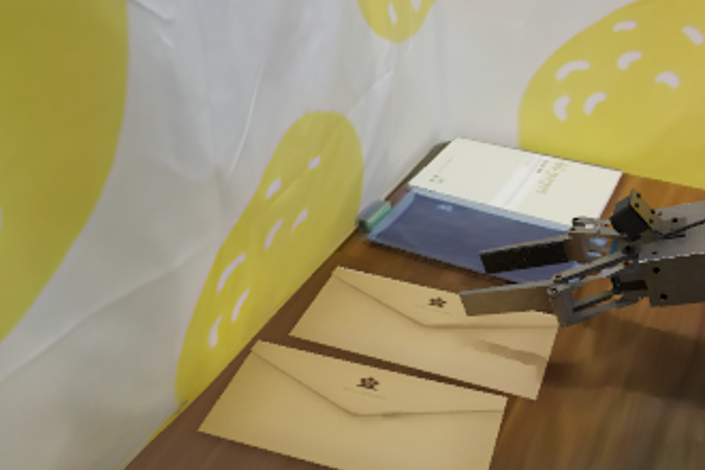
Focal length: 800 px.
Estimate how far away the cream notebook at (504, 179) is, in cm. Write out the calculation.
True size ≈ 20.2 cm
Opposite edges: (428, 164), (608, 200)
Size in the image = sqrt((608 - 428)^2 + (200 - 164)^2) = 184 px
Distance from the camera = focal length * true size / size in the image = 800 * 20.2 / 184 = 87.8 cm
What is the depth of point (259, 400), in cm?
62.0
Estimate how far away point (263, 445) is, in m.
0.58
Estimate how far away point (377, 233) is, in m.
0.80
